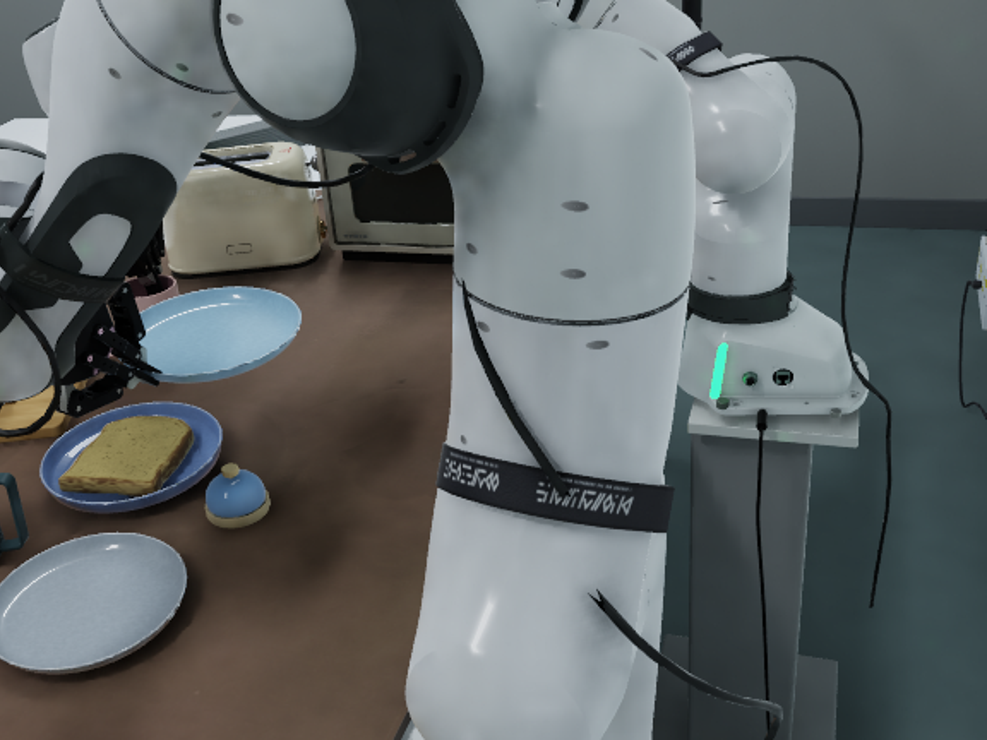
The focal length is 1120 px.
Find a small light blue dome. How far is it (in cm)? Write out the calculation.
Location: (249, 504)
Opposite edges: (208, 486), (265, 514)
Apparent size = √((265 - 208)² + (514 - 486)²) = 64 px
Real size ≈ 6.3 cm
Distance from the camera = focal length × real size / apparent size = 1120 × 6.3 / 64 = 110.2 cm
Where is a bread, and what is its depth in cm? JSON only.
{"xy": [112, 456], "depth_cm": 120.0}
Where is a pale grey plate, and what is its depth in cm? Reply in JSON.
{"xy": [74, 610], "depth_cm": 101.6}
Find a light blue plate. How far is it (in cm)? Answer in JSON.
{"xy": [213, 331], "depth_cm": 112.5}
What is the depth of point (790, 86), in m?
1.26
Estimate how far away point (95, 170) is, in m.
0.60
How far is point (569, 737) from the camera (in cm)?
51.9
